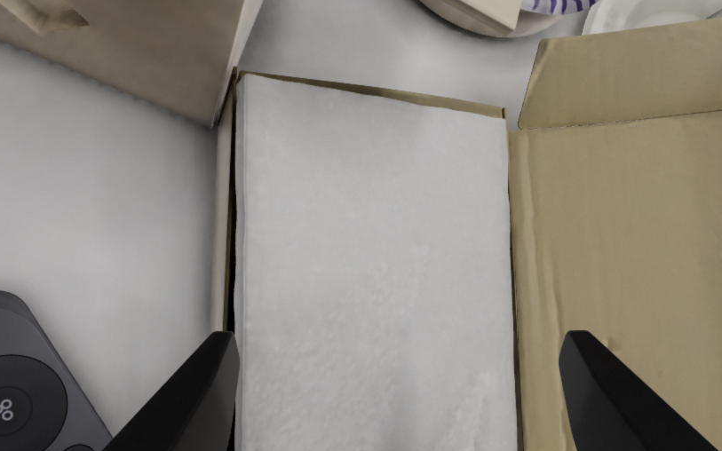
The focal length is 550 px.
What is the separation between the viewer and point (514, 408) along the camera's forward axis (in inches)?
8.72

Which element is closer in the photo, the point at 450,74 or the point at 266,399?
the point at 266,399

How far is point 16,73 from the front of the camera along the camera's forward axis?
228mm

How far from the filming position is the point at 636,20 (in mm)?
356

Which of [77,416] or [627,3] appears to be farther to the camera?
[627,3]

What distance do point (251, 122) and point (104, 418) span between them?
0.424 feet

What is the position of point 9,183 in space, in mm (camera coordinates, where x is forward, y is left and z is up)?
(219, 137, 16)

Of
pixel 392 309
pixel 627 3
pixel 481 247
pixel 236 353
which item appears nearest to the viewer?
pixel 236 353

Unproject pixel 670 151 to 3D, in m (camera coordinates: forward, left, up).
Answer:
(0.239, -0.135, 0.032)

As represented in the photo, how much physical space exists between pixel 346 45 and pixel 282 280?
5.96 inches

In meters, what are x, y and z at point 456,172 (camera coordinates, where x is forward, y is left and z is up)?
(0.220, -0.038, 0.021)

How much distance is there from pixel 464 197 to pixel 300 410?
10.3cm

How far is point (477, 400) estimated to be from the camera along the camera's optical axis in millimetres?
214

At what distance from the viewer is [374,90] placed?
9.09 inches

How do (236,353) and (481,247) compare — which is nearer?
(236,353)

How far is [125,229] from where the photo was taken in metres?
0.230

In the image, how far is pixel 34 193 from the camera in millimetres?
221

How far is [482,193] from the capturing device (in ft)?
0.738

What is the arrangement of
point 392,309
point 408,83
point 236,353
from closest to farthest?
point 236,353, point 392,309, point 408,83

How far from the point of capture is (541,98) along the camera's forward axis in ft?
0.819

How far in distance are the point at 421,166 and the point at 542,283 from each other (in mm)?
77

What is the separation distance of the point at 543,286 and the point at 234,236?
137 mm

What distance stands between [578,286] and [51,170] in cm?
22.3
